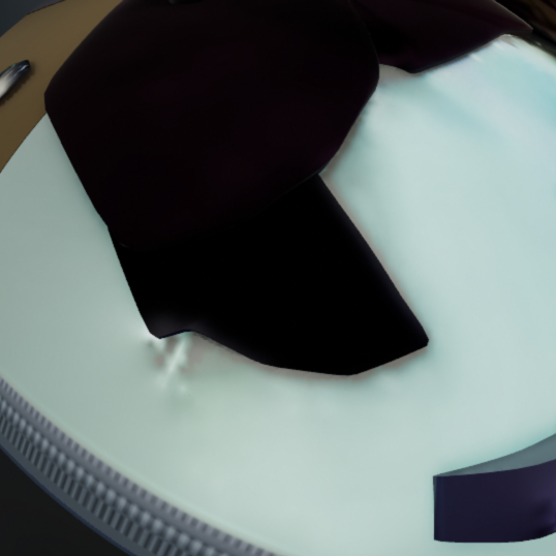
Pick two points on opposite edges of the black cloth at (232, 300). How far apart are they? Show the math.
True size ≈ 10.7 cm
Edges: (144, 323), (380, 262)
Size in pixels = sqrt((380 - 144)^2 + (323 - 262)^2) = 244 px
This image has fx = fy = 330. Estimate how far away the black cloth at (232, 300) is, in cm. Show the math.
Depth = focal length * true size / size in pixels = 330 * 10.7 / 244 = 14.5 cm
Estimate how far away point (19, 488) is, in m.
0.84
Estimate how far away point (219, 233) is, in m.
0.15
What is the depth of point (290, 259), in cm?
14.1
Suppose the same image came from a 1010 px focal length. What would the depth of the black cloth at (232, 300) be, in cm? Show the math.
Depth = focal length * true size / size in pixels = 1010 * 10.7 / 244 = 44.3 cm
